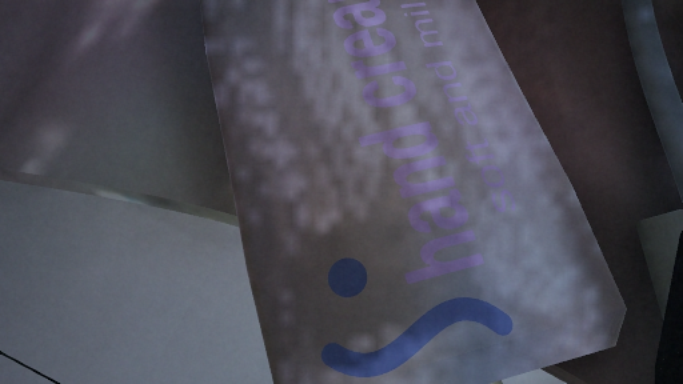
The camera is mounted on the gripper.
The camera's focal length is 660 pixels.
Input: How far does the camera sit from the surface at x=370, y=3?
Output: 13.5cm.
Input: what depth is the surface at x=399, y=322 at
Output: 11.1cm.
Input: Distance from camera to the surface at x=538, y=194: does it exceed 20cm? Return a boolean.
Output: False
